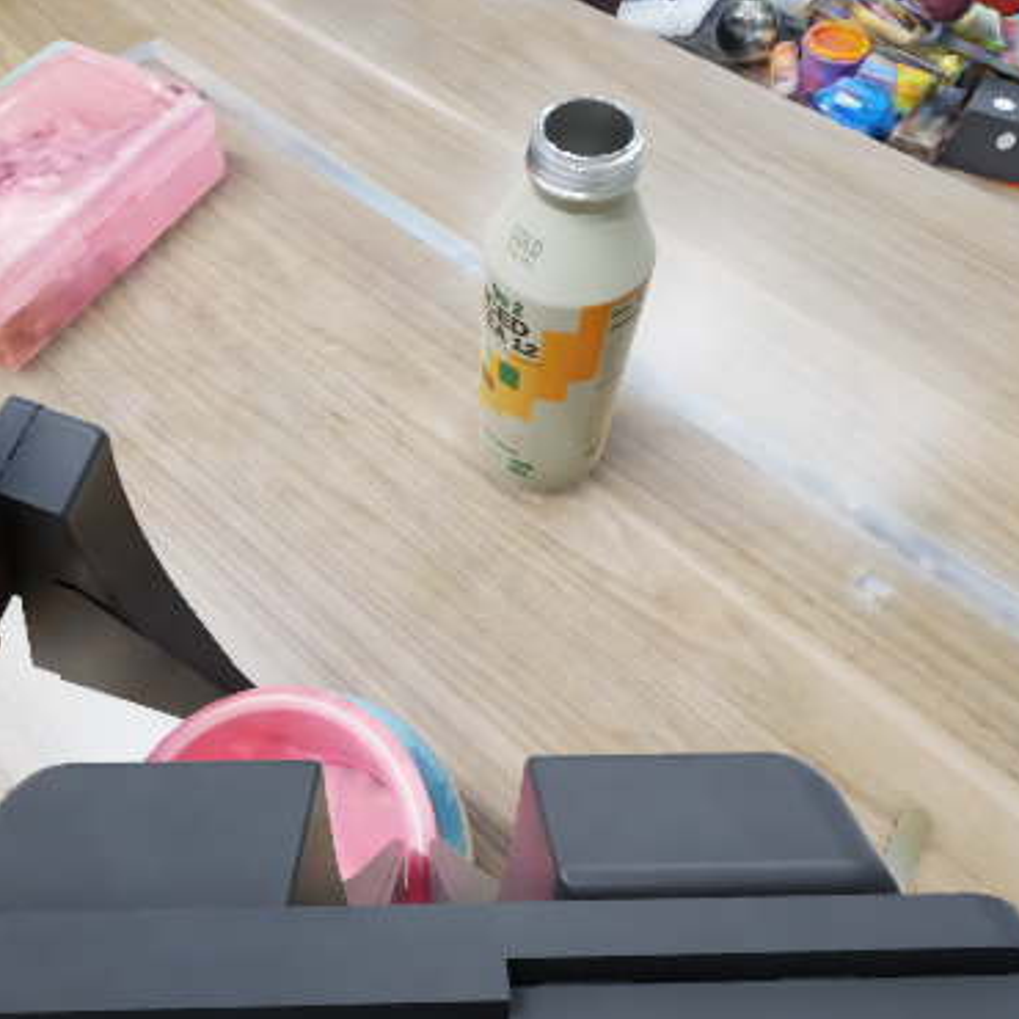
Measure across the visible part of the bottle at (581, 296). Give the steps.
Actual size ≈ 6.3 cm
Edge pixels: (485, 269), (641, 313)
Size in pixels = √((641 - 485)² + (313 - 269)²) = 162 px
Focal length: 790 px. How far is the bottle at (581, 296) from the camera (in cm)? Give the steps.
Distance from the camera = focal length × actual size / size in pixels = 790 × 6.3 / 162 = 30.7 cm
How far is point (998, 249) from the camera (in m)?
0.48
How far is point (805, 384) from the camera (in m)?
0.43
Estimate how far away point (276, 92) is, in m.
0.57
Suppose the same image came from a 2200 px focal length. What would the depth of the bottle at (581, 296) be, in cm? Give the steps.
Distance from the camera = focal length × actual size / size in pixels = 2200 × 6.3 / 162 = 85.6 cm
